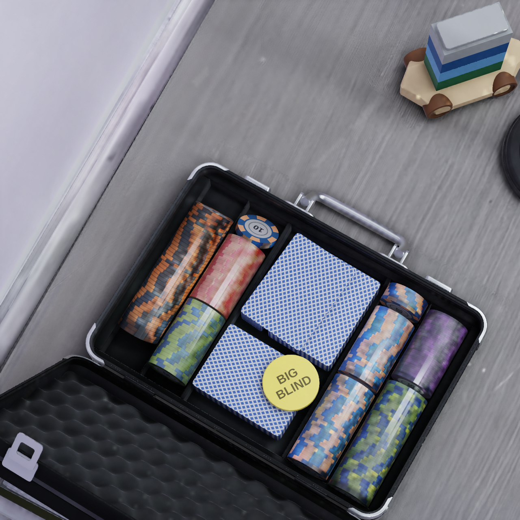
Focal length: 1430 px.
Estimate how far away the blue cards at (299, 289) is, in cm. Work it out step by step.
Actual size ≈ 8.9 cm
Edges: (269, 331), (327, 251)
Size in pixels = √((327 - 269)² + (331 - 251)²) = 99 px
Depth = focal length · actual size / size in pixels = 1430 · 8.9 / 99 = 128.6 cm
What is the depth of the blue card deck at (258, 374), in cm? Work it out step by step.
Actual size ≈ 6.6 cm
Edges: (234, 414), (274, 349)
Size in pixels = √((274 - 234)² + (414 - 349)²) = 76 px
Depth = focal length · actual size / size in pixels = 1430 · 6.6 / 76 = 124.2 cm
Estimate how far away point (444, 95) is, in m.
1.310
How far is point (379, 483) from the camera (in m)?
1.201
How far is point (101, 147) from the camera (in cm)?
136.2
